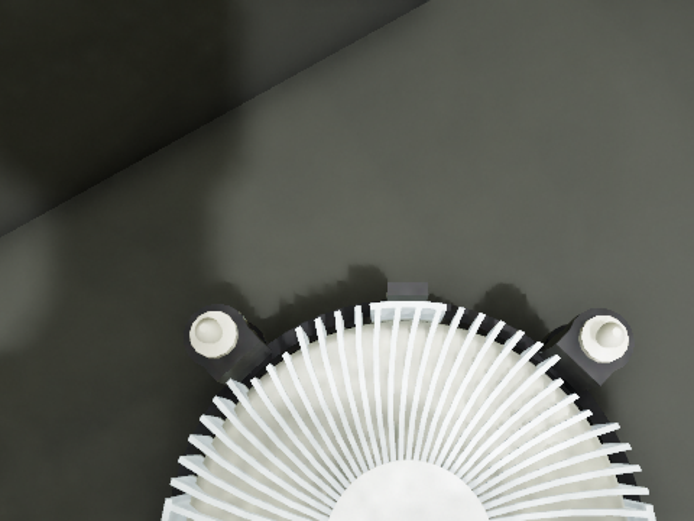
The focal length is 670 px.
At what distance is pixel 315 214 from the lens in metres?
0.184

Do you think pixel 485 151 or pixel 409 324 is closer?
pixel 409 324

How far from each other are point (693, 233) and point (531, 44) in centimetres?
7.1

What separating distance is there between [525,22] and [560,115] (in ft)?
0.104

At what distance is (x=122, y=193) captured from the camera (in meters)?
0.188

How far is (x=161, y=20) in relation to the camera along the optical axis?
14.9 cm

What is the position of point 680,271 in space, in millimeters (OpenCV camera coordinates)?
(89, 3, 174)

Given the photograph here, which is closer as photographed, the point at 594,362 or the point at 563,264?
the point at 594,362

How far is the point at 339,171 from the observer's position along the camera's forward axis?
0.187m

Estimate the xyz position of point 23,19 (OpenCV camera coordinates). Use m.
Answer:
(-0.061, -0.046, 0.129)

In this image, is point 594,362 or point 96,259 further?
point 96,259

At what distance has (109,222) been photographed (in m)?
0.186

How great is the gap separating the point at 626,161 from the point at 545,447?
0.098 metres

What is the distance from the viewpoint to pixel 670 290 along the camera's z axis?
17.3 cm

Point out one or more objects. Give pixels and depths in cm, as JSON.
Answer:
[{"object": "silver finned heatsink", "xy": [479, 413], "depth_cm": 12.1}]

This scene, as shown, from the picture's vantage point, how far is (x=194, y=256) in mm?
182

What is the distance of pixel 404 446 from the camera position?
12.2 centimetres

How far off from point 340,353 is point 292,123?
88mm
